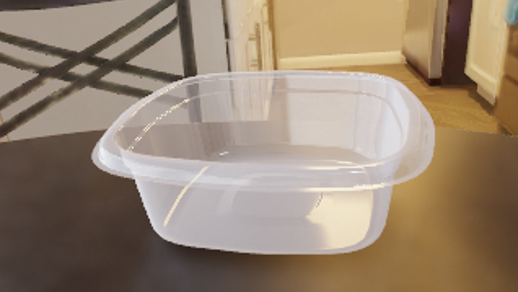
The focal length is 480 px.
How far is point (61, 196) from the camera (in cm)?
32.5
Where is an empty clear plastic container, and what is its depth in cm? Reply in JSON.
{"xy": [346, 129], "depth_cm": 34.2}
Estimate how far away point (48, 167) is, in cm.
37.4
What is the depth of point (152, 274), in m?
0.239
